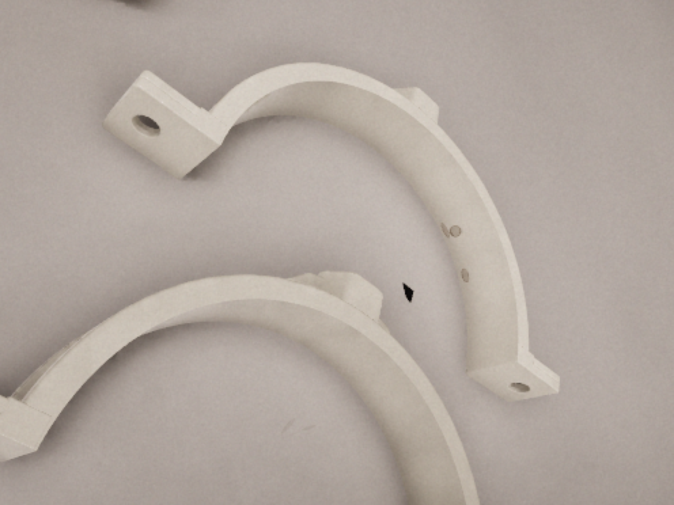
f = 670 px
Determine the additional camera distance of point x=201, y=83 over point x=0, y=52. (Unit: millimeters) 32
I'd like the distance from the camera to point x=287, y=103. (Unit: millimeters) 184
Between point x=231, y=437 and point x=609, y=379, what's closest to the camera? point x=231, y=437
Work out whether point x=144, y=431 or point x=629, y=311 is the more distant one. point x=629, y=311
